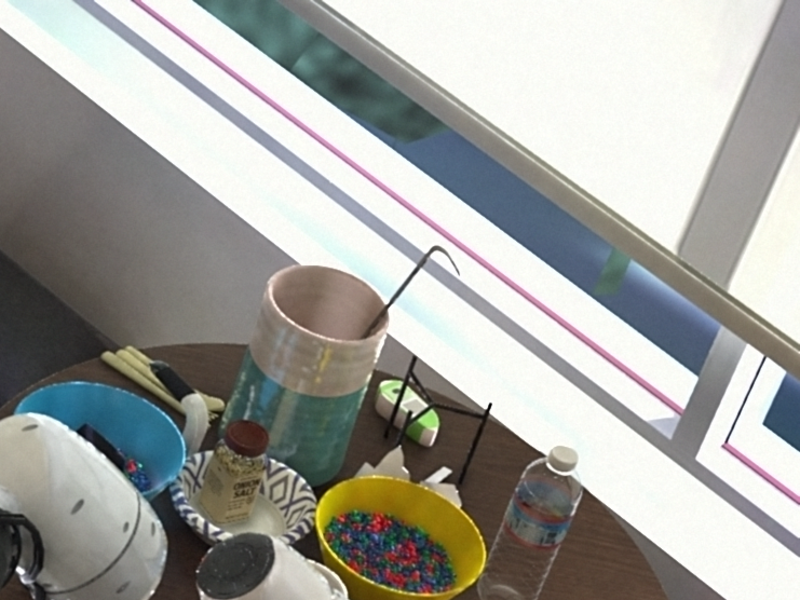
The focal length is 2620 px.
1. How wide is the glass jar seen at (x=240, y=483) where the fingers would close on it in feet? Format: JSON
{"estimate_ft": 0.2}
